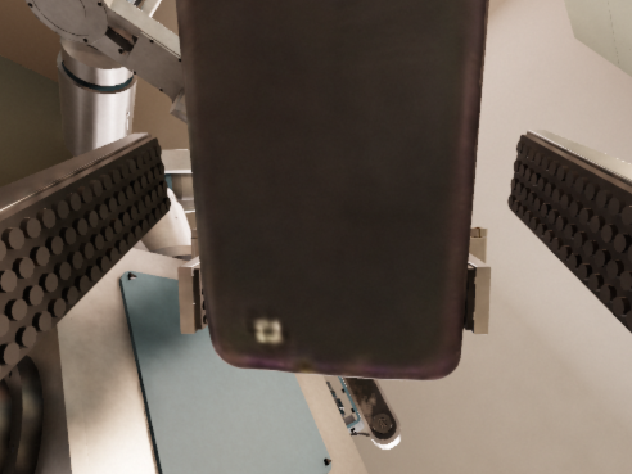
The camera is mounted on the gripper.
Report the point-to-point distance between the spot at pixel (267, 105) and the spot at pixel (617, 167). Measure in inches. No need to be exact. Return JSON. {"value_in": 3}
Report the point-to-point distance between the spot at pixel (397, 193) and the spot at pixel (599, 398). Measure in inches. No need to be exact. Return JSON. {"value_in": 62}
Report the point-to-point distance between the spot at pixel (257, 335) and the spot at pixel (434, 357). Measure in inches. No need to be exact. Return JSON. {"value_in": 2}
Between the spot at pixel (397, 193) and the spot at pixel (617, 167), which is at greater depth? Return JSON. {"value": "spot at pixel (397, 193)"}
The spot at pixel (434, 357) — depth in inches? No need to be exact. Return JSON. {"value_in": 6}
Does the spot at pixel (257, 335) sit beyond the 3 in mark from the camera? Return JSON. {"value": true}
